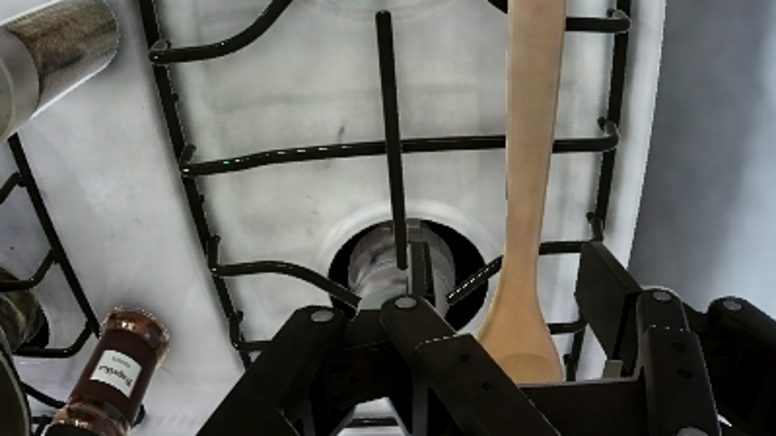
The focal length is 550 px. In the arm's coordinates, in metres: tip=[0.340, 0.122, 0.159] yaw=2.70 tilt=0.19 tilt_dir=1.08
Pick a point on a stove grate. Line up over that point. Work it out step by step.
Stove grate: pixel (185, 168)
Going straight down, the gripper lands at: (472, 148)
Offset right in the picture ≈ -0.137 m
Offset up in the picture ≈ -0.006 m
Picture right, in the arm's axes = (cos(yaw), sin(yaw)) = (cos(2.70), sin(2.70)) = (-0.904, 0.427)
Picture up, in the arm's axes = (-sin(yaw), cos(yaw)) = (-0.427, -0.904)
Move = offset right × picture right + offset up × picture up = -0.137 × (-0.904, 0.427) + (-0.006) × (-0.427, -0.904) = (0.126, -0.053) m
Target = tip + move = (0.340, 0.122) + (0.126, -0.053) = (0.466, 0.069) m
Distance to move = √(0.126² + (-0.053)²) = 0.137 m
Lined up already (within 0.02 m)? 0.137 ≥ 0.02, so no
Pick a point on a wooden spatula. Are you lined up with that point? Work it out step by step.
Wooden spatula: pixel (535, 55)
Going straight down, the gripper lands at: (472, 148)
Offset right in the picture ≈ 0.021 m
Offset up in the picture ≈ 0.049 m
Picture right, in the arm's axes = (cos(yaw), sin(yaw)) = (cos(2.70), sin(2.70)) = (-0.904, 0.427)
Picture up, in the arm's axes = (-sin(yaw), cos(yaw)) = (-0.427, -0.904)
Move = offset right × picture right + offset up × picture up = 0.021 × (-0.904, 0.427) + 0.049 × (-0.427, -0.904) = (-0.040, -0.035) m
Target = tip + move = (0.340, 0.122) + (-0.040, -0.035) = (0.300, 0.087) m
Distance to move = √((-0.040)² + (-0.035)²) = 0.053 m
Lined up (within 0.02 m)? 0.053 ≥ 0.02, so no
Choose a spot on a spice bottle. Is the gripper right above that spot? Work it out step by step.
Spice bottle: pixel (82, 20)
Going straight down, the gripper lands at: (472, 148)
Offset right in the picture ≈ -0.171 m
Offset up in the picture ≈ 0.075 m
Picture right, in the arm's axes = (cos(yaw), sin(yaw)) = (cos(2.70), sin(2.70)) = (-0.904, 0.427)
Picture up, in the arm's axes = (-sin(yaw), cos(yaw)) = (-0.427, -0.904)
Move = offset right × picture right + offset up × picture up = -0.171 × (-0.904, 0.427) + 0.075 × (-0.427, -0.904) = (0.123, -0.141) m
Target = tip + move = (0.340, 0.122) + (0.123, -0.141) = (0.463, -0.019) m
Distance to move = √(0.123² + (-0.141)²) = 0.187 m
Lined up (within 0.02 m)? 0.187 ≥ 0.02, so no
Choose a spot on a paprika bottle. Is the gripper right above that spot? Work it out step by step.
Paprika bottle: pixel (135, 343)
Going straight down, the gripper lands at: (472, 148)
Offset right in the picture ≈ -0.199 m
Offset up in the picture ≈ -0.120 m
Picture right, in the arm's axes = (cos(yaw), sin(yaw)) = (cos(2.70), sin(2.70)) = (-0.904, 0.427)
Picture up, in the arm's axes = (-sin(yaw), cos(yaw)) = (-0.427, -0.904)
Move = offset right × picture right + offset up × picture up = -0.199 × (-0.904, 0.427) + (-0.120) × (-0.427, -0.904) = (0.231, 0.024) m
Target = tip + move = (0.340, 0.122) + (0.231, 0.024) = (0.571, 0.146) m
Distance to move = √(0.231² + 0.024²) = 0.232 m
Lined up (within 0.02 m)? 0.232 ≥ 0.02, so no
